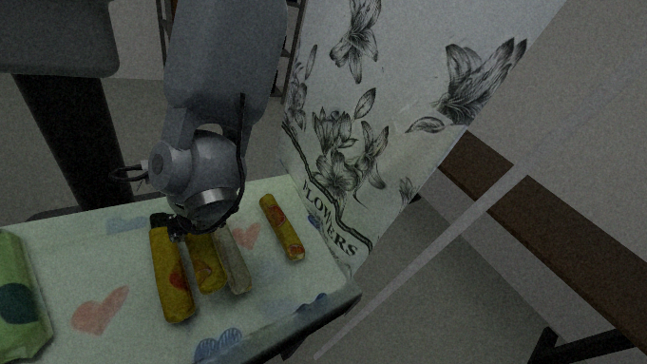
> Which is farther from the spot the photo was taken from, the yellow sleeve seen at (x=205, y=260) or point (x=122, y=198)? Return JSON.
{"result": "point (x=122, y=198)"}
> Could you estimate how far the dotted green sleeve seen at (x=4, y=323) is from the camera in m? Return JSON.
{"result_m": 0.404}
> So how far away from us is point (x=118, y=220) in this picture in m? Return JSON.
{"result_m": 0.605}
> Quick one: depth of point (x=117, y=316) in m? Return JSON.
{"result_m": 0.481}
